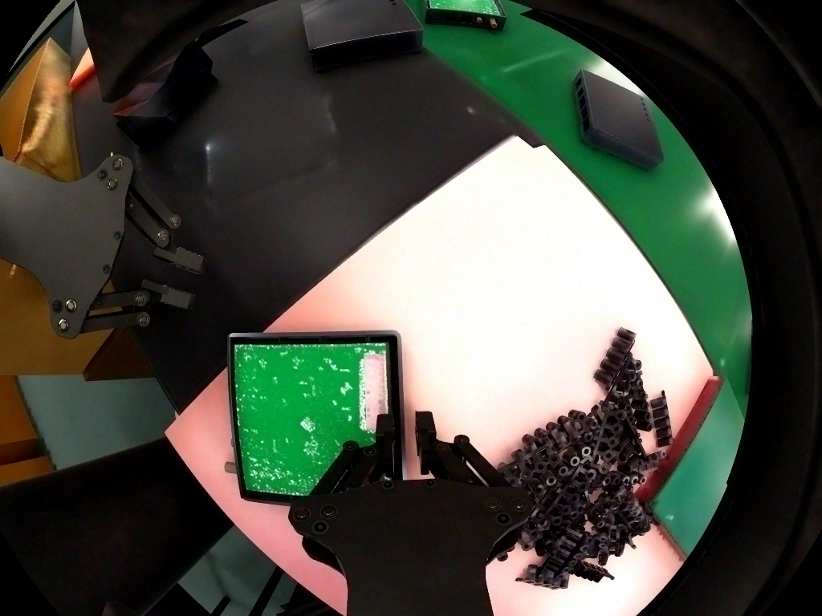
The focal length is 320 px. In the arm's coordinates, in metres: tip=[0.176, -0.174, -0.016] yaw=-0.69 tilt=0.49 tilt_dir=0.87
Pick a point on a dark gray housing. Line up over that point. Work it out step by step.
Dark gray housing: pixel (626, 115)
Going straight down, the gripper lands at: (404, 415)
Gap right in the image: about 0.280 m
Gap up in the image: about 0.289 m
Image right, in the arm's axes = (cos(yaw), sin(yaw)) = (cos(-0.69), sin(-0.69)) = (0.771, -0.637)
Image up, in the arm's axes = (-sin(yaw), cos(yaw)) = (0.637, 0.771)
Move = gap right * image right + gap up * image up = 0.280 * (0.771, -0.637) + 0.289 * (0.637, 0.771) = (0.400, 0.044) m
Goal = tip + move = (0.176, -0.174) + (0.400, 0.044) = (0.576, -0.130) m
Length of the move = sqrt(0.400^2 + 0.044^2) = 0.402 m
Lined up before the move (within 0.02 m)? 0.402 >= 0.02, so no
